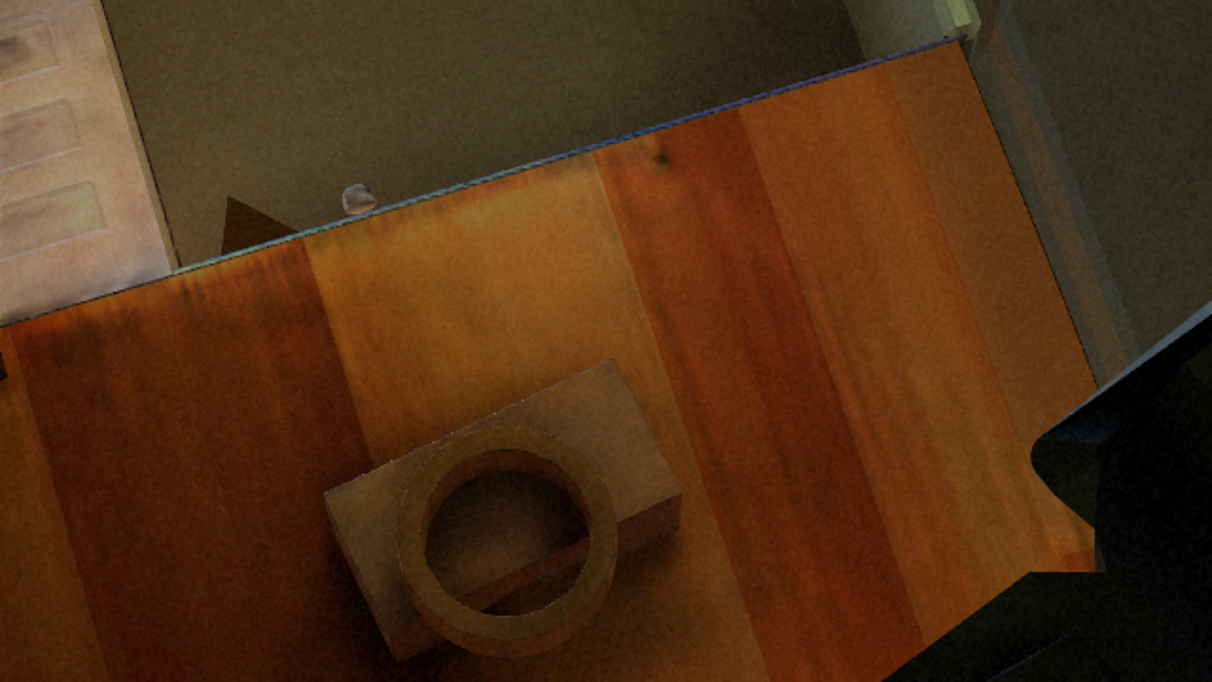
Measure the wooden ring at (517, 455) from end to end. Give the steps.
True size: about 4.2 cm
Edges: (506, 426), (506, 657)
Size in pixels = 657 - 426 = 231 px
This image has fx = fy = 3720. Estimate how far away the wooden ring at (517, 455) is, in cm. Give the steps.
Distance from the camera = focal length * true size / size in pixels = 3720 * 4.2 / 231 = 67.6 cm
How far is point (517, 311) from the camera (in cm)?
72.7
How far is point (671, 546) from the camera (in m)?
0.714
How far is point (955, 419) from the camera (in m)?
0.721
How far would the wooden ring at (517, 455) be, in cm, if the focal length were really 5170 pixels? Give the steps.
Distance from the camera = focal length * true size / size in pixels = 5170 * 4.2 / 231 = 94.0 cm
